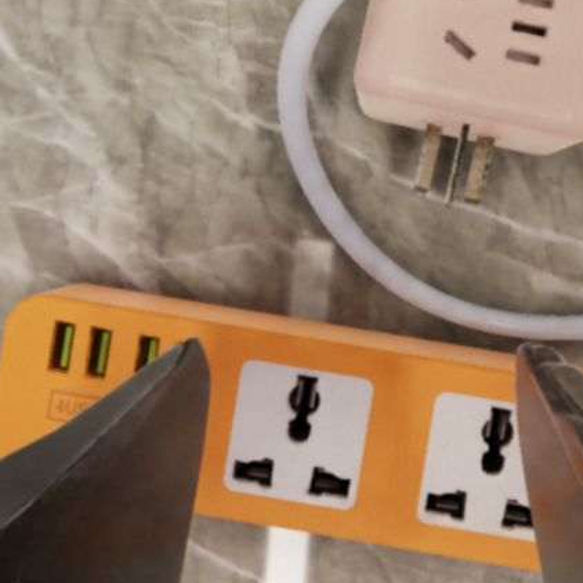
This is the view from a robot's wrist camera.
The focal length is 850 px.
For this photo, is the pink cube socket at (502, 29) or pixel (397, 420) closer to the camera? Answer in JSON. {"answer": "pink cube socket at (502, 29)"}
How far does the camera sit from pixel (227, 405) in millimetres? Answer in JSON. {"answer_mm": 221}
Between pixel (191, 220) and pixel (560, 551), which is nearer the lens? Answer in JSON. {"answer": "pixel (560, 551)"}
